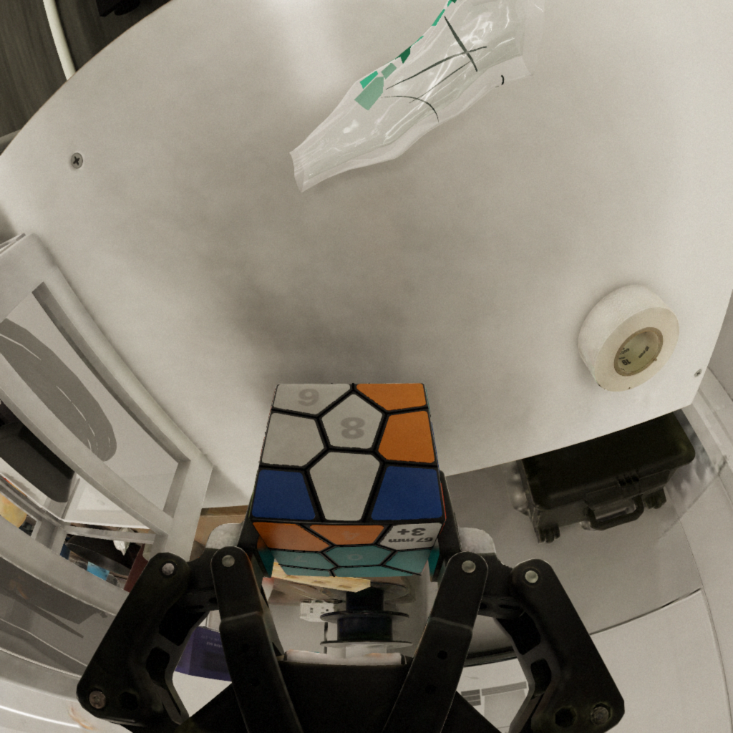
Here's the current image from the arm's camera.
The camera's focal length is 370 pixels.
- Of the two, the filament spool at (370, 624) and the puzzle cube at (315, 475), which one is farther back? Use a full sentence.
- As for the filament spool at (370, 624) and the puzzle cube at (315, 475), the farther away is the filament spool.
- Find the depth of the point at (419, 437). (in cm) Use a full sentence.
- Relative to the camera, the point at (419, 437) sits at a depth of 12 cm.
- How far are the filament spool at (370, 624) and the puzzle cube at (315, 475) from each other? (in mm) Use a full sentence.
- From the filament spool at (370, 624) to the puzzle cube at (315, 475) it is 735 mm.
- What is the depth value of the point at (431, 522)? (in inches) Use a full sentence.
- The point at (431, 522) is at a depth of 4 in.
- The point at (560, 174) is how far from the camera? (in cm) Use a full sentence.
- Measured from the camera, the point at (560, 174) is 11 cm away.
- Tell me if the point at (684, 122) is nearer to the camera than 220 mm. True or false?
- True
